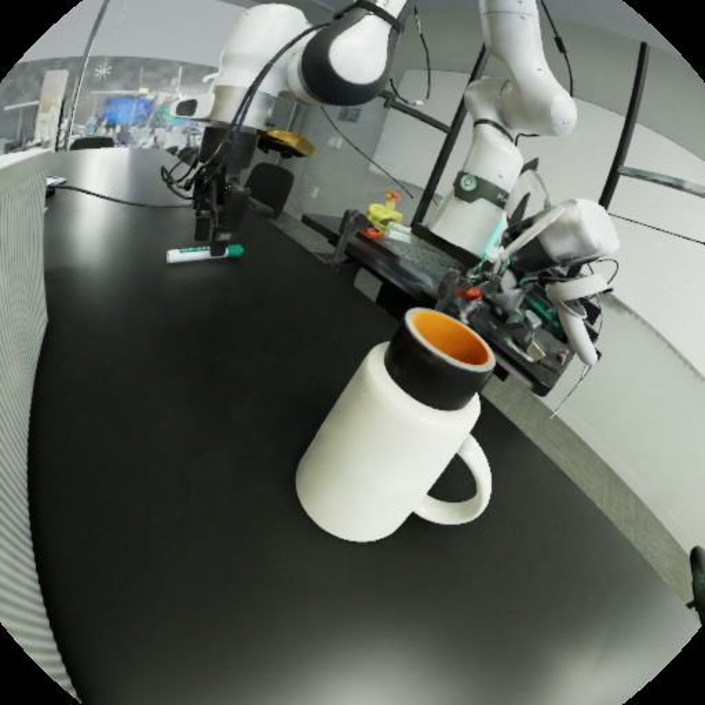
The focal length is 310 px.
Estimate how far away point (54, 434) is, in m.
0.130
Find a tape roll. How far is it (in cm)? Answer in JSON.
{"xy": [445, 373], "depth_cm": 11.2}
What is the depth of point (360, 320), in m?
0.391
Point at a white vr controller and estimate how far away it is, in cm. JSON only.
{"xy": [577, 338], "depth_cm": 34.1}
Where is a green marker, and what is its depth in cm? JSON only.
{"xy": [186, 255], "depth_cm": 36.0}
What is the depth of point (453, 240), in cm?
52.5
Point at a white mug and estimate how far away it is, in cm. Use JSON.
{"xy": [394, 459], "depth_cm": 12.5}
